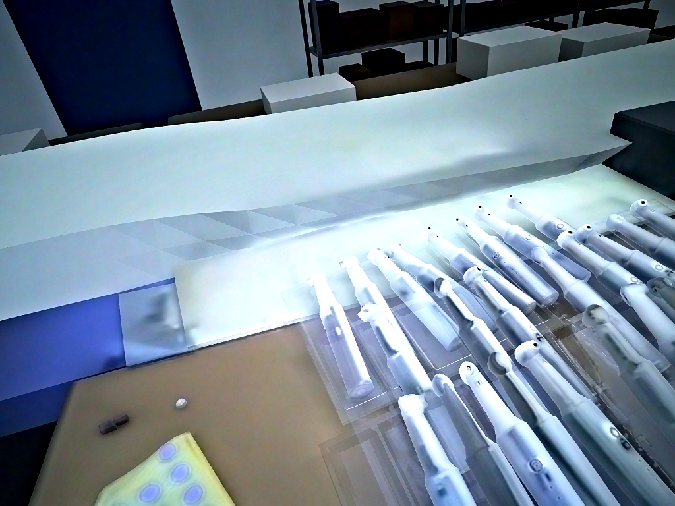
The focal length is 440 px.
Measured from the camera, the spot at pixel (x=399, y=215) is 78.3 cm away.
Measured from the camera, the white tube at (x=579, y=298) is 52.3 cm away.
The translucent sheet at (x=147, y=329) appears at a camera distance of 62.3 cm.
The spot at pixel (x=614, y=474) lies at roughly 36.7 cm from the camera.
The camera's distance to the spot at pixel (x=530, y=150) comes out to 81.0 cm.
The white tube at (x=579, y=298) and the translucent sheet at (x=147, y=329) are 56.9 cm apart.
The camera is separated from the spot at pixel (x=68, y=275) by 71.1 cm.
